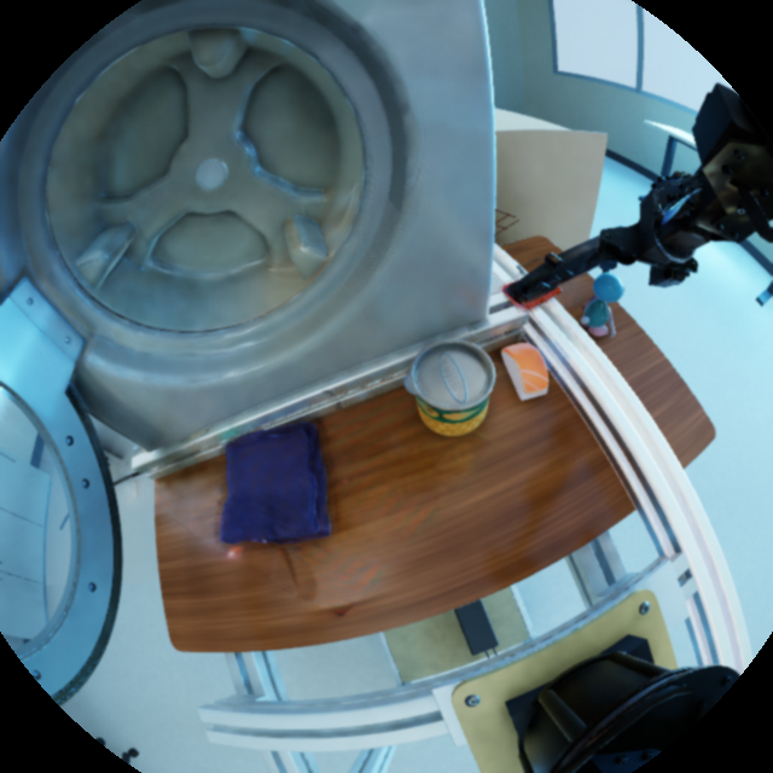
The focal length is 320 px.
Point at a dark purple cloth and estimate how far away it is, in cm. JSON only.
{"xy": [277, 497], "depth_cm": 24.7}
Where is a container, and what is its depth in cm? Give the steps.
Pixel: (454, 370)
Edges: (415, 356), (490, 393)
Size in pixels = √((490 − 415)² + (393 − 356)²) = 84 px
Actual size ≈ 6.7 cm
Depth = focal length × actual size / size in pixels = 320 × 6.7 / 84 = 25.5 cm
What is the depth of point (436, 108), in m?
0.12
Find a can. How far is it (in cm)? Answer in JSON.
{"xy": [443, 418], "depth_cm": 23.9}
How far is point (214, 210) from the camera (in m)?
0.22
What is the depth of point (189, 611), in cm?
20.9
